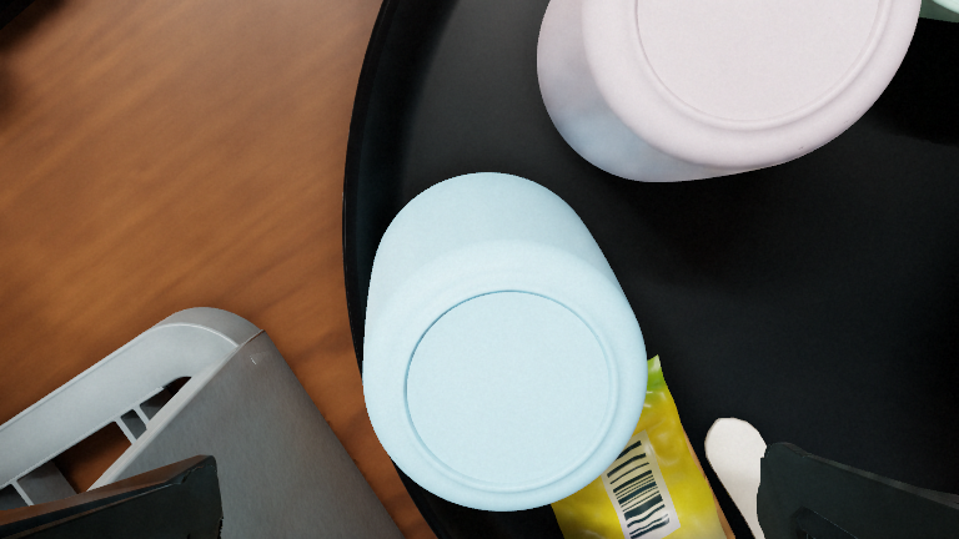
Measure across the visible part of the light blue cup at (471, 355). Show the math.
True size ≈ 5.4 cm
Edges: (367, 407), (618, 282)
Size in pixels = √((618 - 367)² + (407 - 282)²) = 280 px
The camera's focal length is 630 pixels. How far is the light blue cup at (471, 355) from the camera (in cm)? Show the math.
Depth = focal length × true size / size in pixels = 630 × 5.4 / 280 = 12.2 cm
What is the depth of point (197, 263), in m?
0.226
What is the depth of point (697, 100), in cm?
11.0
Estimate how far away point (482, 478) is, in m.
0.125
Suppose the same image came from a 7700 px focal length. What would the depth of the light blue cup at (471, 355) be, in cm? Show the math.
Depth = focal length × true size / size in pixels = 7700 × 5.4 / 280 = 148.5 cm
